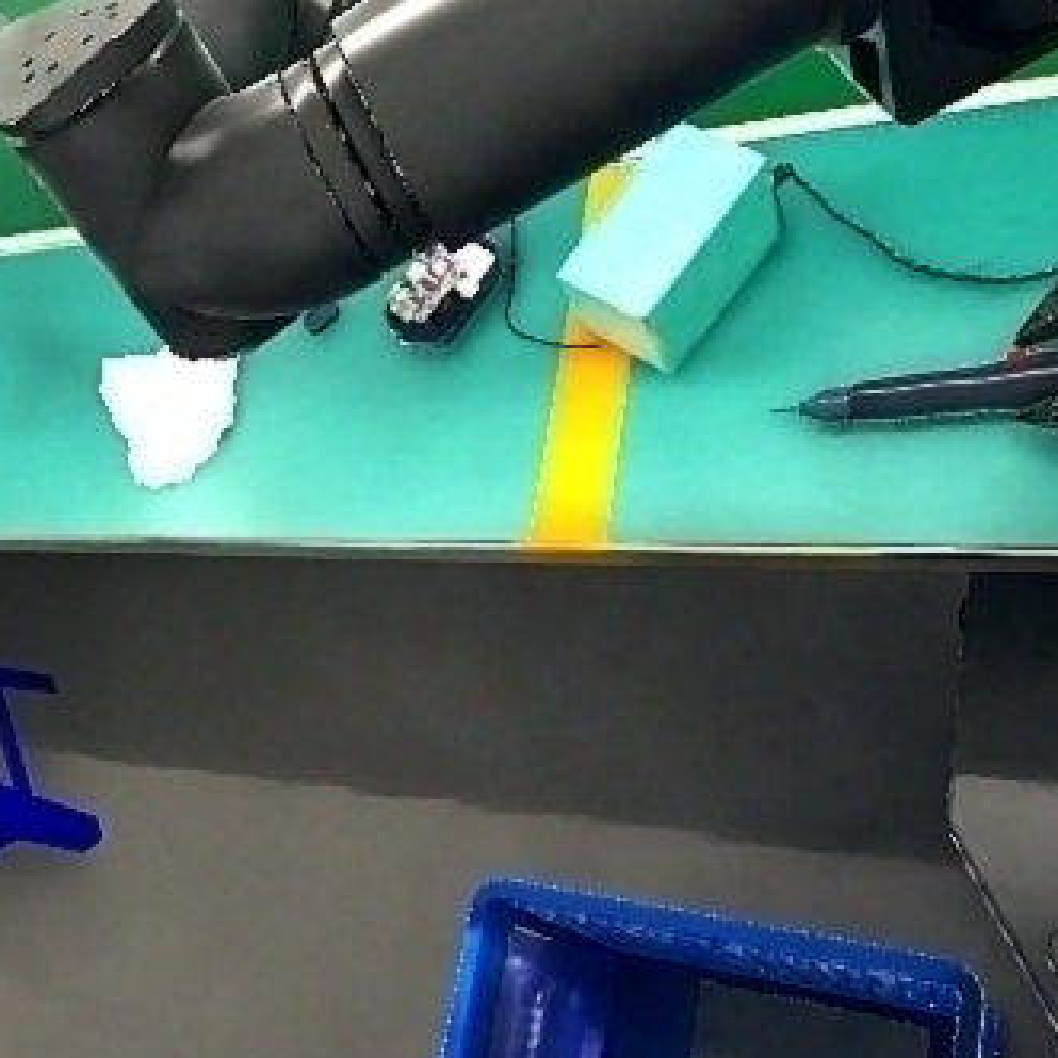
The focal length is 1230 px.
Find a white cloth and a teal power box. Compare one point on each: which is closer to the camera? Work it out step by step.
White cloth: pixel (155, 407), depth ≈ 125.9 cm
Teal power box: pixel (685, 193), depth ≈ 95.1 cm
Depths: 95.1 < 125.9
Answer: teal power box
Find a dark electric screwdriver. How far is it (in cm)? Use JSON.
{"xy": [931, 391], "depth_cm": 88.3}
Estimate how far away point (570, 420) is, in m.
1.05
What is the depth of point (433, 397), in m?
1.12
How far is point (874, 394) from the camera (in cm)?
90.3
